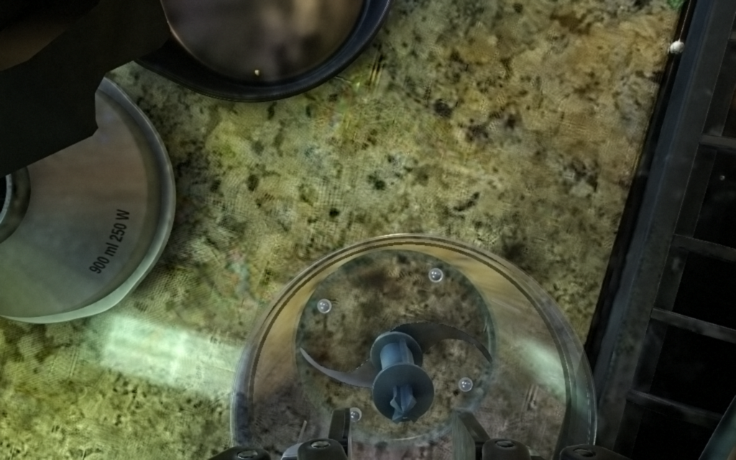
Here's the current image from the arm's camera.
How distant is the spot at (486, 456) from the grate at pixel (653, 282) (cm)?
19.5 centimeters
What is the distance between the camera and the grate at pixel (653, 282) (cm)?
26.1 centimeters
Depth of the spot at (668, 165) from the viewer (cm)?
26.1 centimeters
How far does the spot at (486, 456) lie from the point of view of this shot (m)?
0.118 meters
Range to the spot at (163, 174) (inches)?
9.8 inches
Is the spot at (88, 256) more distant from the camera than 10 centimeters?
yes
